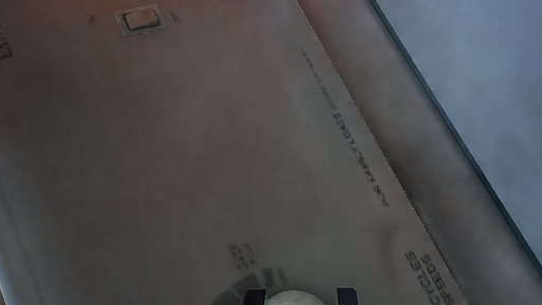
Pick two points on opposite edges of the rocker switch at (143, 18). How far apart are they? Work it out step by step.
Real size ≈ 1.3 cm
Opposite edges: (129, 23), (155, 15)
Size in pixels = √((155 − 129)² + (23 − 15)²) = 27 px
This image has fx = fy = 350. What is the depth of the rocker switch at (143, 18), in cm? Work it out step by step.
Depth = focal length × real size ÷ size in pixels = 350 × 1.3 ÷ 27 = 16.9 cm
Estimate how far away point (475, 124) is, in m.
0.165
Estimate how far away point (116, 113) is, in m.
0.155
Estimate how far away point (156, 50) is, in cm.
16.8
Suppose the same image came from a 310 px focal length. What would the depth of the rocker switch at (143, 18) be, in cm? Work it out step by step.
Depth = focal length × real size ÷ size in pixels = 310 × 1.3 ÷ 27 = 14.9 cm
